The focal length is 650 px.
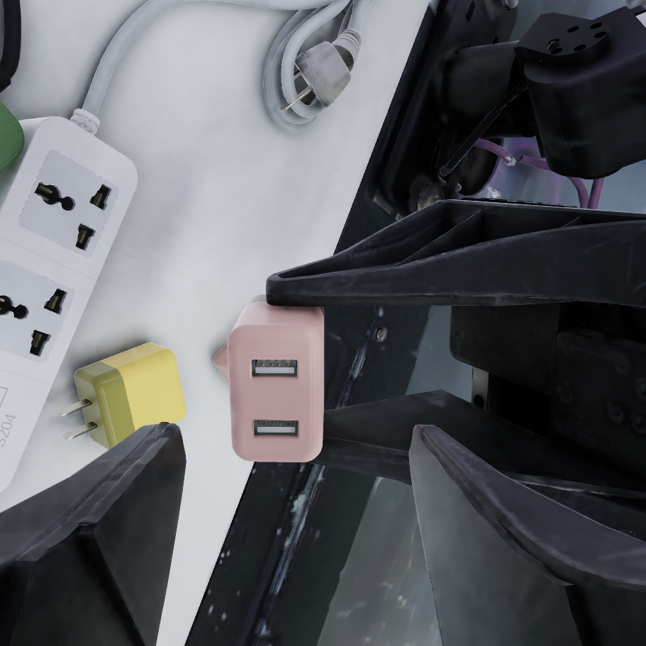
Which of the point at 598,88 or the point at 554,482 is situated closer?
the point at 554,482

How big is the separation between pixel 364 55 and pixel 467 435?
30.5 cm

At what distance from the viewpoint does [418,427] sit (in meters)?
0.142

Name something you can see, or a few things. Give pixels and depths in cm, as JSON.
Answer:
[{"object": "pink plug", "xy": [279, 403], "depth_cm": 18.2}, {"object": "yellow plug", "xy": [156, 391], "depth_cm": 32.7}]

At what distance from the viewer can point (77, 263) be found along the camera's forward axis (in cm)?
28.2

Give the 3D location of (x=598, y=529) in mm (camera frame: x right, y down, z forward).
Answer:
(36, 27, 86)

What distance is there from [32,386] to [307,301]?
148 mm

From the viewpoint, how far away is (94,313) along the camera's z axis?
1.067ft

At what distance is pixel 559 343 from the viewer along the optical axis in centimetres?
20.7

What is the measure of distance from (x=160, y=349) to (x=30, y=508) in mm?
242

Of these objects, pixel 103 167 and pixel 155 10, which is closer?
pixel 103 167

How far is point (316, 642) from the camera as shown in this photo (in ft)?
1.641

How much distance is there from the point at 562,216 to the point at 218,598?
0.343 meters

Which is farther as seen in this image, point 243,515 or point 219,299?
point 243,515

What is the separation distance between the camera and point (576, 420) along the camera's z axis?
205 mm

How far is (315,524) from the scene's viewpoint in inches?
18.73

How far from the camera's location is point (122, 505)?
0.331 ft

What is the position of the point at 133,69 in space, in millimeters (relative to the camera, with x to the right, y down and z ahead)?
(-92, -123, 319)
